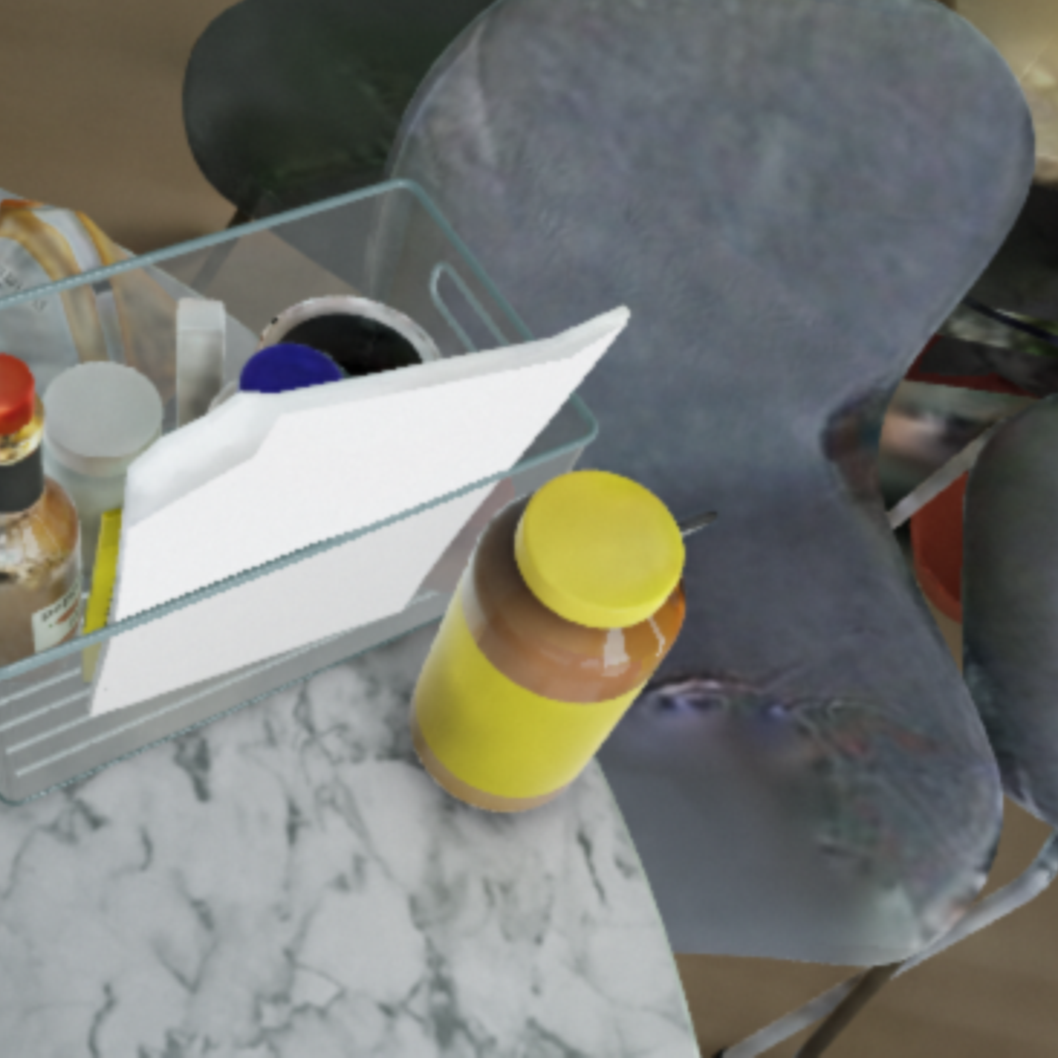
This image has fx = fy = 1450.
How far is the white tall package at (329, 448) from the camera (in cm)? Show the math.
Actual span: about 16.9 cm
Opposite edges: (121, 528), (612, 340)
Apparent span = sqrt((612 - 121)^2 + (528 - 340)^2) = 526 px
Distance = focal length * actual span / apparent span = 1450 * 16.9 / 526 = 46.6 cm
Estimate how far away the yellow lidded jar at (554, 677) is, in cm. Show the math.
Actual span: about 7.3 cm
Opposite edges: (445, 617), (621, 714)
Apparent span = sqrt((621 - 445)^2 + (714 - 617)^2) = 201 px
Distance = focal length * actual span / apparent span = 1450 * 7.3 / 201 = 52.7 cm
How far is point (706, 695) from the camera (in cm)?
97.5
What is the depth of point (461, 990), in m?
0.560
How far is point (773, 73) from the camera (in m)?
0.887
